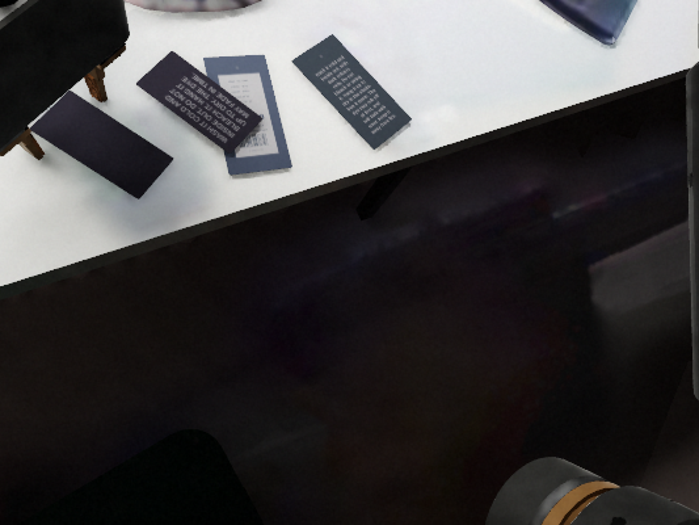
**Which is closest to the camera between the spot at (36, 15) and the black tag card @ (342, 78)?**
the spot at (36, 15)

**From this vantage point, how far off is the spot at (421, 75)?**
~55.1 centimetres

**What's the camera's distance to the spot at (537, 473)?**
~28.4 centimetres

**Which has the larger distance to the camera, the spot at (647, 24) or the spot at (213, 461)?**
the spot at (213, 461)

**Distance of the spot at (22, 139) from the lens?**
~39.4 centimetres

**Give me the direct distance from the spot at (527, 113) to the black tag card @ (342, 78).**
~21.3 centimetres

